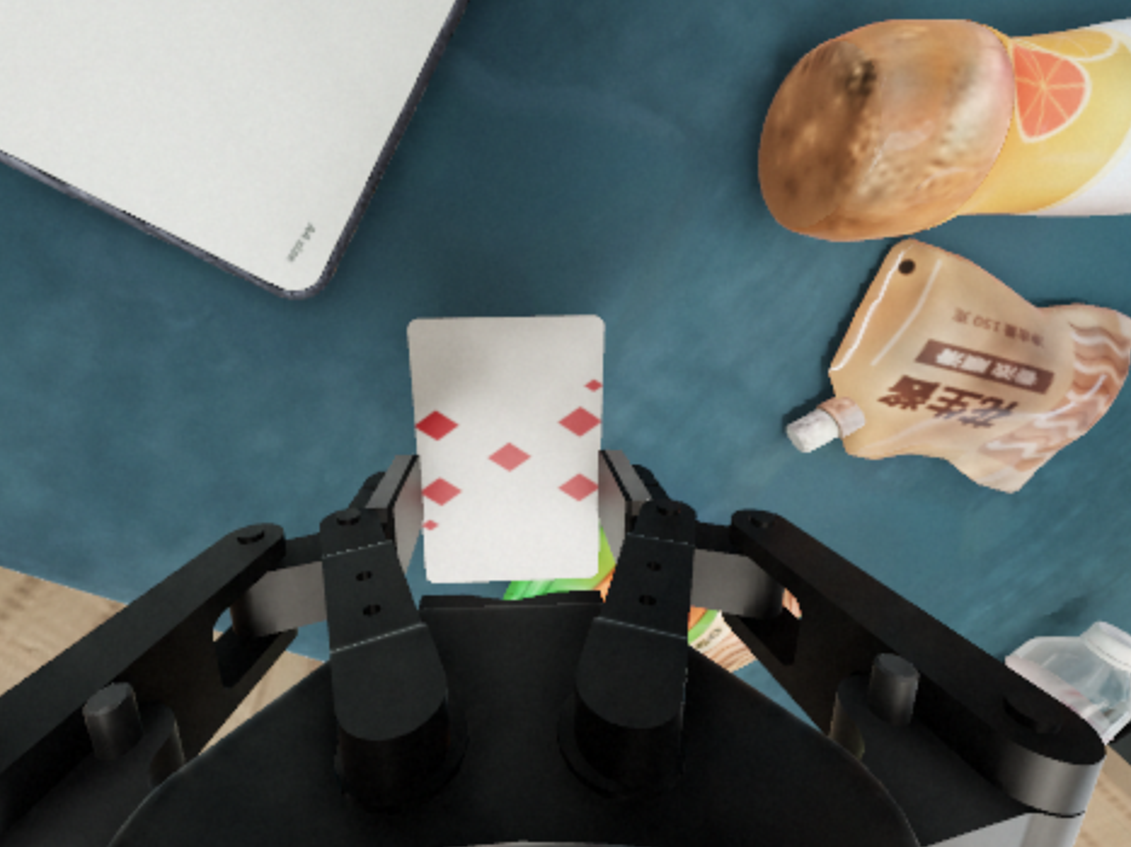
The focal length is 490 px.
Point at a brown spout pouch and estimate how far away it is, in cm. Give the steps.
Pixel: (1032, 388)
Opposite edges: (947, 459), (1008, 288)
Size in the image = sqrt((1008 - 947)^2 + (459 - 288)^2) = 182 px
Actual size ≈ 9.6 cm
Depth = focal length * actual size / size in the image = 490 * 9.6 / 182 = 25.8 cm
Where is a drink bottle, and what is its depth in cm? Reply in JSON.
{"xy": [1107, 102], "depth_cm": 15.3}
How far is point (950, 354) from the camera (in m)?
0.24
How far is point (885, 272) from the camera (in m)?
0.23
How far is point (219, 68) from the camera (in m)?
0.16
